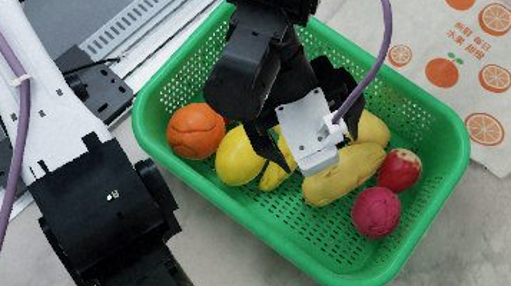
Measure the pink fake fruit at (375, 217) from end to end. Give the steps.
Real span: about 6.2 cm
Opposite edges: (375, 187), (375, 238)
Apparent span = 238 - 187 = 51 px
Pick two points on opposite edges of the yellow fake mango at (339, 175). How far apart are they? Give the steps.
Real span: about 11.7 cm
Opposite edges: (307, 203), (377, 144)
Apparent span = sqrt((377 - 307)^2 + (203 - 144)^2) = 92 px
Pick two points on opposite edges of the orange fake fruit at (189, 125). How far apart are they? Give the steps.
Real span: about 7.0 cm
Opposite edges: (176, 112), (215, 151)
Apparent span = sqrt((215 - 176)^2 + (151 - 112)^2) = 55 px
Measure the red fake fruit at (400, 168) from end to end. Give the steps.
Real span: about 5.6 cm
Opposite edges: (400, 148), (400, 193)
Apparent span = 193 - 148 = 45 px
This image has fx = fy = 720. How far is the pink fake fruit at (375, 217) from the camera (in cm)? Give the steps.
Depth = focal length * real span / apparent span = 720 * 6.2 / 51 = 87.5 cm
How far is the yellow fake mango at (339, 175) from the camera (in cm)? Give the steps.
Depth = focal length * real span / apparent span = 720 * 11.7 / 92 = 91.6 cm
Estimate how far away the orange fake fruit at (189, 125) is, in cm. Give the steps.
Depth = focal length * real span / apparent span = 720 * 7.0 / 55 = 91.6 cm
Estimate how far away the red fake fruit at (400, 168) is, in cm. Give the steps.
Depth = focal length * real span / apparent span = 720 * 5.6 / 45 = 89.6 cm
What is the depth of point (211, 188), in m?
0.832
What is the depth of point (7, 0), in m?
0.511
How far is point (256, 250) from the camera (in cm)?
90.9
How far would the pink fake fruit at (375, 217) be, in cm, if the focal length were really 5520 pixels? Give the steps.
Depth = focal length * real span / apparent span = 5520 * 6.2 / 51 = 671.1 cm
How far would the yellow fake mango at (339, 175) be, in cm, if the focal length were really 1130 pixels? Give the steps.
Depth = focal length * real span / apparent span = 1130 * 11.7 / 92 = 143.7 cm
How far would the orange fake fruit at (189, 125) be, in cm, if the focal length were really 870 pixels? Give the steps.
Depth = focal length * real span / apparent span = 870 * 7.0 / 55 = 110.7 cm
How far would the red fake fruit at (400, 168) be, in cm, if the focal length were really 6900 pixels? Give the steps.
Depth = focal length * real span / apparent span = 6900 * 5.6 / 45 = 858.7 cm
